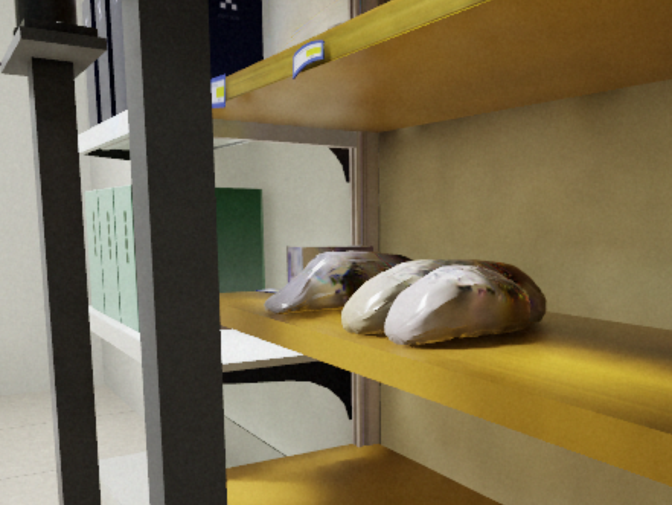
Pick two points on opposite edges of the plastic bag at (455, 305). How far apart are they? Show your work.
Physical size: about 7.0 cm
Opposite edges: (450, 265), (460, 337)
Apparent size = sqrt((460 - 450)^2 + (337 - 265)^2) = 73 px
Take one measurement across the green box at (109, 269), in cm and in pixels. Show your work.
Physical size: about 28.1 cm
Opposite edges: (105, 189), (113, 318)
Apparent size = sqrt((113 - 105)^2 + (318 - 189)^2) = 129 px
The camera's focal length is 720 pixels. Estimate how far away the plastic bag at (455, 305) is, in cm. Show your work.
Distance = focal length * physical size / apparent size = 720 * 7.0 / 73 = 69.0 cm
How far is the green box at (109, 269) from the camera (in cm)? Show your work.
Distance = focal length * physical size / apparent size = 720 * 28.1 / 129 = 156.8 cm
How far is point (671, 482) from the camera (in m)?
0.379
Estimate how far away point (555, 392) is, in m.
0.465
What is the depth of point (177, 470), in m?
0.475
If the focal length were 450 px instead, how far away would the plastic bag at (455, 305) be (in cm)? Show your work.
Distance = focal length * physical size / apparent size = 450 * 7.0 / 73 = 43.2 cm
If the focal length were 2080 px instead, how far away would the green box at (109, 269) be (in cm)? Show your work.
Distance = focal length * physical size / apparent size = 2080 * 28.1 / 129 = 453.1 cm
